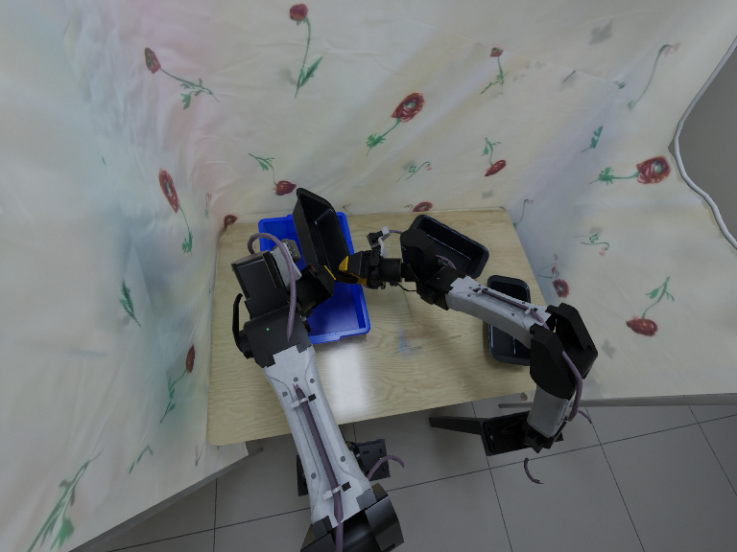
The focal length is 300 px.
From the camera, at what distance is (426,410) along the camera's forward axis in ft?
4.772

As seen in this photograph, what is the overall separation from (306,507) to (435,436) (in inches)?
25.01

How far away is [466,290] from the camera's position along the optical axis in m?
0.565

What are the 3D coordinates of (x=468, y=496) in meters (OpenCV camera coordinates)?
(0.447, 0.987, 1.326)

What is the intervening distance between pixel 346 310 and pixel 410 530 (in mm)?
1086

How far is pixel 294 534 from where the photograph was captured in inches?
47.58

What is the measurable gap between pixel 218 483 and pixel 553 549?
146.0 cm

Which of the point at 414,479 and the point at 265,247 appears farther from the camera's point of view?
the point at 414,479

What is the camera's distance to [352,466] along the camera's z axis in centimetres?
30.5

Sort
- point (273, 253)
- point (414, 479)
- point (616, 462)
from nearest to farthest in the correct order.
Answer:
point (273, 253)
point (414, 479)
point (616, 462)

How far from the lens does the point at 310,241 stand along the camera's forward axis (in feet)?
2.058

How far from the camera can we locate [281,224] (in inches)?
33.95

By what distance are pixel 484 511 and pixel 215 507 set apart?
1.144 meters

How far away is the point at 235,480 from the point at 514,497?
1.235m

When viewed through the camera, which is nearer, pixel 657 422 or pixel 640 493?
pixel 640 493

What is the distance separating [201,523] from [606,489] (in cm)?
180.4

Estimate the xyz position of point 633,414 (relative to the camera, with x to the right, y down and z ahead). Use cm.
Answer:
(138.8, 72.5, 155.4)

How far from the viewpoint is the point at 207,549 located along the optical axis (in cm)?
116.2

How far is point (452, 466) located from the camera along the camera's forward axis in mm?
1368

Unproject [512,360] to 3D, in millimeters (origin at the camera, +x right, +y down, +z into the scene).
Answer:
(382, 225, 787)

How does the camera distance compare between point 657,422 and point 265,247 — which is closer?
point 265,247

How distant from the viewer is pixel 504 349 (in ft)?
2.794

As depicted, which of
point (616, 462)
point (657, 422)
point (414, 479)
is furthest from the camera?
point (657, 422)
